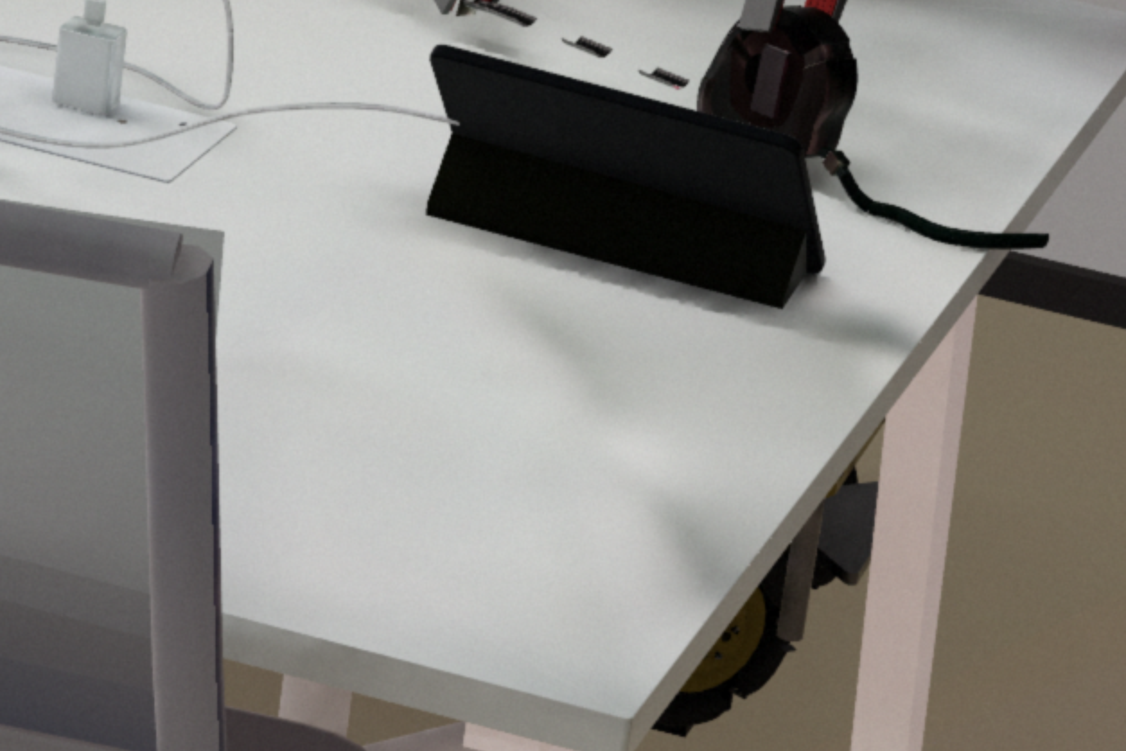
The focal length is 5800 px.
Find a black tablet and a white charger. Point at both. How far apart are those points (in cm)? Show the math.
Black tablet: at (694, 230), depth ≈ 338.1 cm
White charger: at (83, 76), depth ≈ 346.3 cm
Offset across the image ≈ 38.0 cm
Depth offset = 346.3 - 338.1 = 8.2 cm
Distance = √(offset across the image² + depth offset²) = √(38.0² + 8.2²) = 38.9 cm
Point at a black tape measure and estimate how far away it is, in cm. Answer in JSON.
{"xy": [809, 97], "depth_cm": 352.2}
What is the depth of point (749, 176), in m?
3.337
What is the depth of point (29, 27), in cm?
359.3
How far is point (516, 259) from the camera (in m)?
3.372
